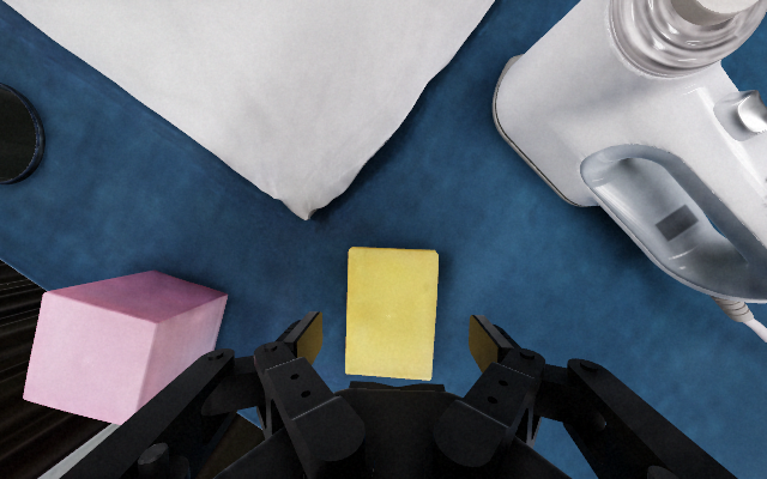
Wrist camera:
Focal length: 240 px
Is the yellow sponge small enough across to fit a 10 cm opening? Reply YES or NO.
YES

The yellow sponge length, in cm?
10.0

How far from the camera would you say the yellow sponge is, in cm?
18.1

